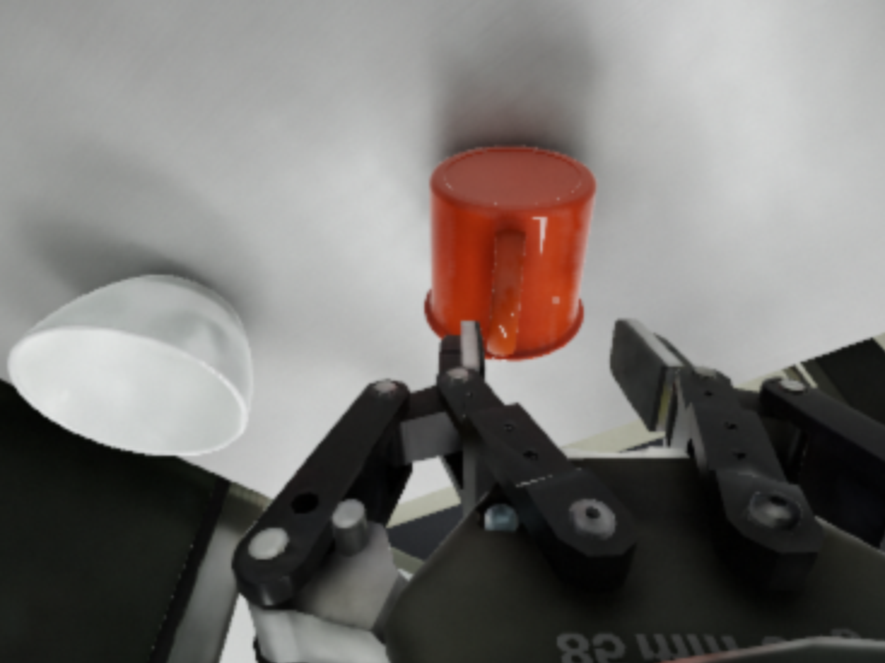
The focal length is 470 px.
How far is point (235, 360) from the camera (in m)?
0.285
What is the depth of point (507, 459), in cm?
8.3
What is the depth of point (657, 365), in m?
0.129
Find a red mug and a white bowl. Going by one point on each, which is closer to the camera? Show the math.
Red mug: pixel (536, 213), depth: about 19.2 cm
White bowl: pixel (184, 345), depth: about 25.5 cm
Depths: 19.2 < 25.5
Closer to the camera: red mug
